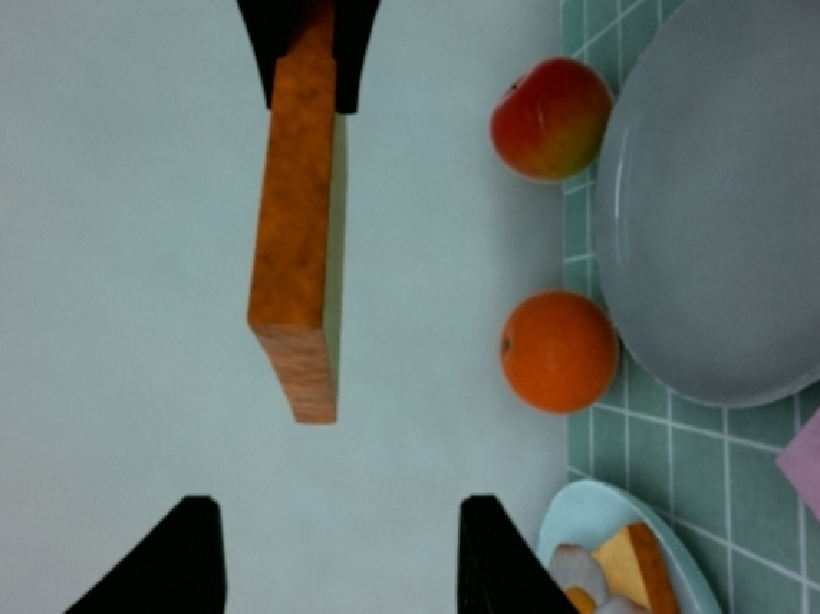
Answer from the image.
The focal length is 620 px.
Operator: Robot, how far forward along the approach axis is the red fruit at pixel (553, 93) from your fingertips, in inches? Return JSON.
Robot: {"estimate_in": 10.7}
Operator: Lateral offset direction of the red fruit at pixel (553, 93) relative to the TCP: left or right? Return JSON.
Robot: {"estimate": "right"}
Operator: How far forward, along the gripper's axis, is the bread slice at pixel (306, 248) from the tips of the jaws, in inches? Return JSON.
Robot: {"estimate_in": 1.4}
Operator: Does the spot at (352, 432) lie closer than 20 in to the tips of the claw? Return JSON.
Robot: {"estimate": true}
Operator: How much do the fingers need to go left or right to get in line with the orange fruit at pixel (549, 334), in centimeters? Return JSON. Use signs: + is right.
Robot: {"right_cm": 9.7}
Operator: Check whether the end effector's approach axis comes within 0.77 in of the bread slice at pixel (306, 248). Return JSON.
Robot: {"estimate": false}
